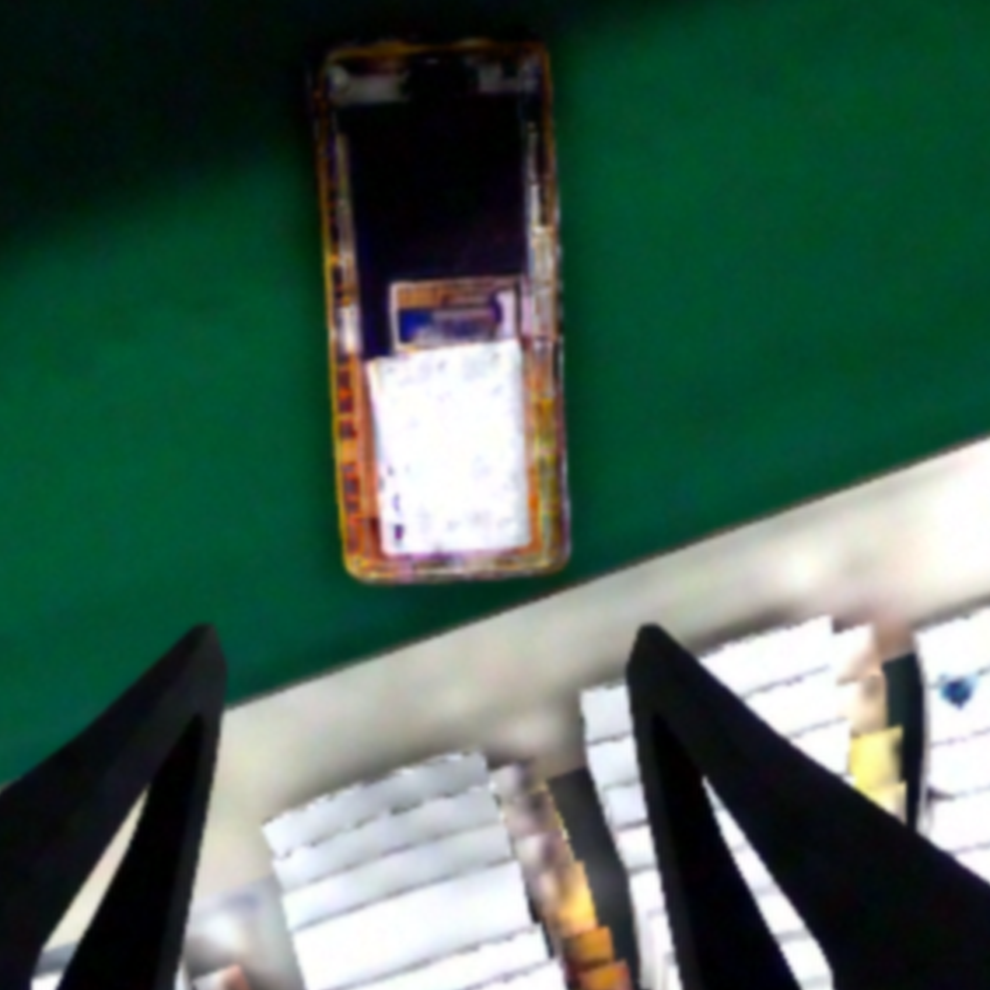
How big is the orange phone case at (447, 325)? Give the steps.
True size: about 12.5 cm
Opposite edges: (422, 35), (469, 580)
Size in the image = sqrt((469 - 422)^2 + (580 - 35)^2) = 547 px
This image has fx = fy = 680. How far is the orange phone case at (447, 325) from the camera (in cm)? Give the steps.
Distance from the camera = focal length * true size / size in the image = 680 * 12.5 / 547 = 15.5 cm
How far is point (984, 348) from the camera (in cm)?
16.6
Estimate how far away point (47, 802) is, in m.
0.074
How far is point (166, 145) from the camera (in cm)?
16.2
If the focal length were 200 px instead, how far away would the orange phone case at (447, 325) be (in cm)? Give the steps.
Distance from the camera = focal length * true size / size in the image = 200 * 12.5 / 547 = 4.6 cm
